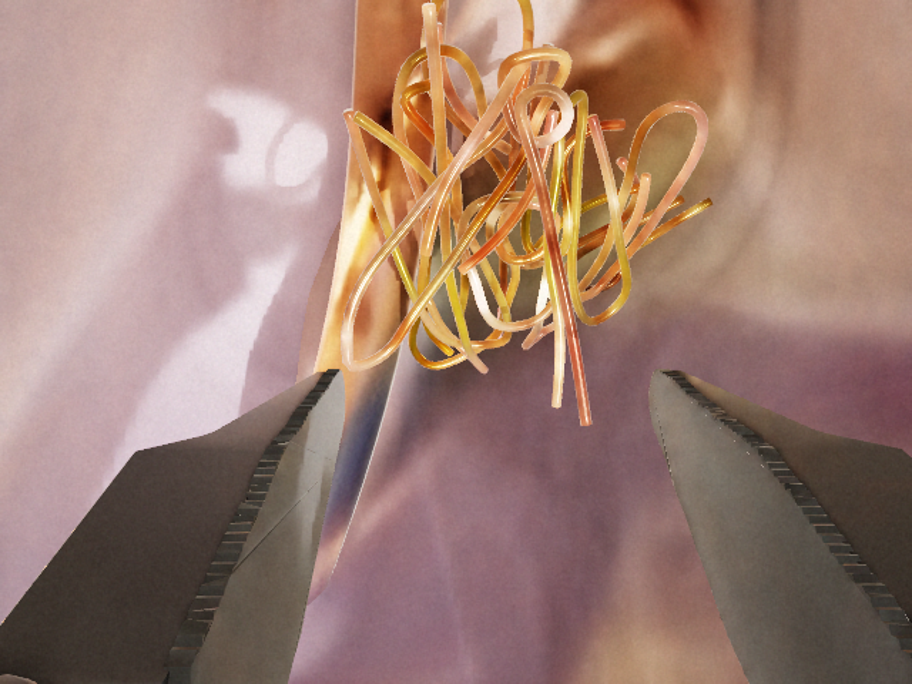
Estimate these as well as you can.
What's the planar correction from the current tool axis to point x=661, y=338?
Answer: right: 4.8 centimeters, down: 2.8 centimeters
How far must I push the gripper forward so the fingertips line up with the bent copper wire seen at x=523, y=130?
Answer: 1.7 centimeters
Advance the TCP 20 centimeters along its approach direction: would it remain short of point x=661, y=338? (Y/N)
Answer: N
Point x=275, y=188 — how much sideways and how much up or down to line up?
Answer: left: 5.0 centimeters, up: 1.1 centimeters
